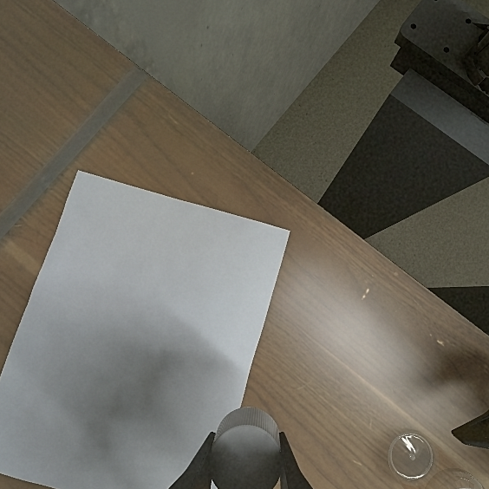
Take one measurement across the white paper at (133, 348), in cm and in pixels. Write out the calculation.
Real span ≈ 21.5 cm
Endpoints: (22, 316), (247, 381)
Apparent span = √((247 − 22)² + (381 − 316)²) = 234 px
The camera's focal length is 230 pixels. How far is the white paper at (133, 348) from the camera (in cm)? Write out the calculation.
Distance from the camera = focal length × real span / apparent span = 230 × 21.5 / 234 = 21.1 cm
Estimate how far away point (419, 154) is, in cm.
28.3
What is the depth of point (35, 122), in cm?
23.3
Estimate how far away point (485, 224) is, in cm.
114.1
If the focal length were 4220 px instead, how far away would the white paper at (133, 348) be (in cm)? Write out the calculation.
Distance from the camera = focal length × real span / apparent span = 4220 × 21.5 / 234 = 387.7 cm
